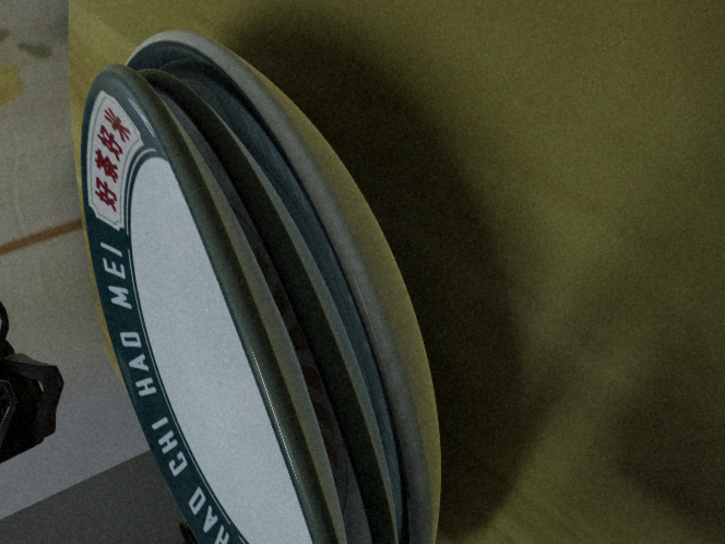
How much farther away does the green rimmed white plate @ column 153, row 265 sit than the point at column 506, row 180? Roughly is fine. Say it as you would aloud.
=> Three inches.
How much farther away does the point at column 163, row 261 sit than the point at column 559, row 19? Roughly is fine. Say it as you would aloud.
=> Three inches.
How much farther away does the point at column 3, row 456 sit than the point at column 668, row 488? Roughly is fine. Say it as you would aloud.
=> Eight inches.
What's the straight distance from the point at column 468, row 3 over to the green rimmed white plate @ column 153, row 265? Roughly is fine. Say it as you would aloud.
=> Six inches.
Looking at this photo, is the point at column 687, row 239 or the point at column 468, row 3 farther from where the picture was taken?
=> The point at column 468, row 3.
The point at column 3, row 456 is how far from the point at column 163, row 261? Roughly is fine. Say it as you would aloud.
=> Ten inches.
